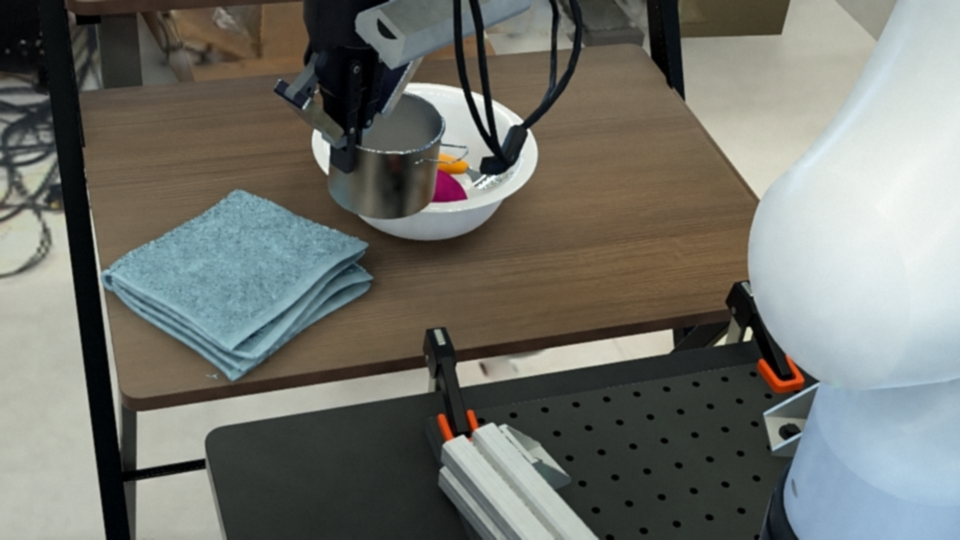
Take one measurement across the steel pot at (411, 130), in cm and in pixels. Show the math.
Real span ≈ 10.6 cm
Opposite edges: (350, 210), (444, 117)
Span in the image = sqrt((444 - 350)^2 + (210 - 117)^2) = 132 px
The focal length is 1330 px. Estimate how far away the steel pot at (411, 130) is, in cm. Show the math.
Depth = focal length * real span / span in the image = 1330 * 10.6 / 132 = 106.8 cm
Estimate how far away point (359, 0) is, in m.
0.913
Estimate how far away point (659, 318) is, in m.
1.167
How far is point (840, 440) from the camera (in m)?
0.641
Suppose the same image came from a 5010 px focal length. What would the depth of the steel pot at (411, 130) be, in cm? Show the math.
Depth = focal length * real span / span in the image = 5010 * 10.6 / 132 = 402.3 cm
